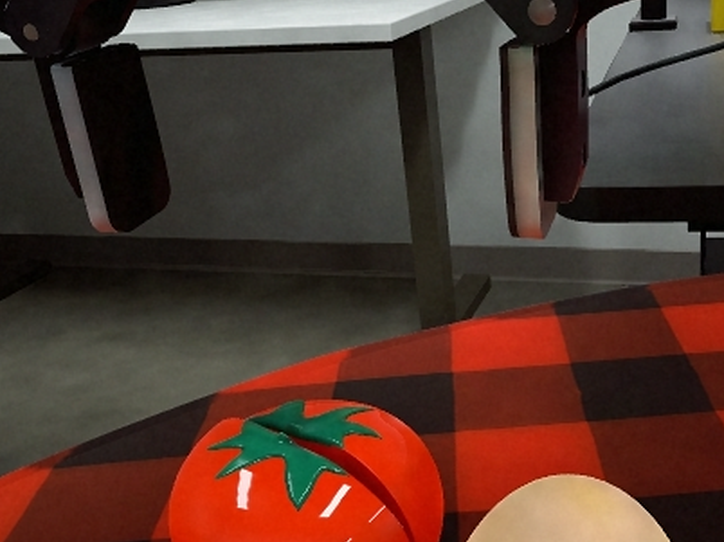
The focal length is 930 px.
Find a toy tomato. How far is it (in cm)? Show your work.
Position in the image: (289, 521)
Opposite edges: (169, 517), (443, 517)
Size in pixels = 443 - 169 = 274 px
Real size: about 5.7 cm
Depth = focal length * real size / size in pixels = 930 * 5.7 / 274 = 19.3 cm
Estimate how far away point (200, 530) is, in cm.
18.7
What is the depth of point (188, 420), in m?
0.30
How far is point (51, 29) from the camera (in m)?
0.18
